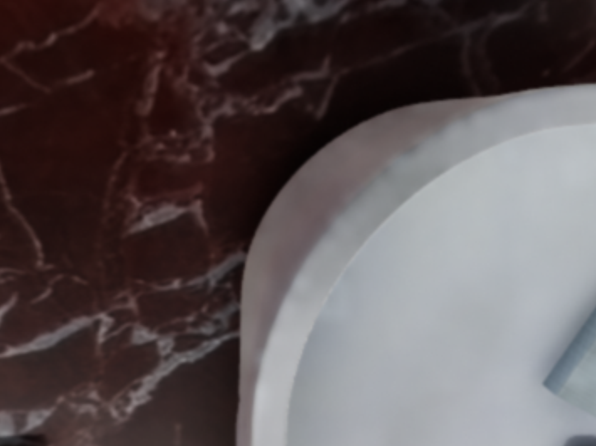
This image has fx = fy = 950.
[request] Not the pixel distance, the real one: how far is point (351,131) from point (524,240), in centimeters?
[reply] Straight line: 5.4 centimeters.
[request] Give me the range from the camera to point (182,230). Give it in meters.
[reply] Close to 0.198 meters.
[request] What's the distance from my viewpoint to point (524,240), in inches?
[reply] Approximately 8.5 inches.
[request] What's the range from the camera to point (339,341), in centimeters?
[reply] Somewhere near 21.0 centimeters.
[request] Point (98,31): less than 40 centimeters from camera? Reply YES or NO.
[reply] YES.
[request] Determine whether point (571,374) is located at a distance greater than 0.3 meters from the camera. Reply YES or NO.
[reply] NO.
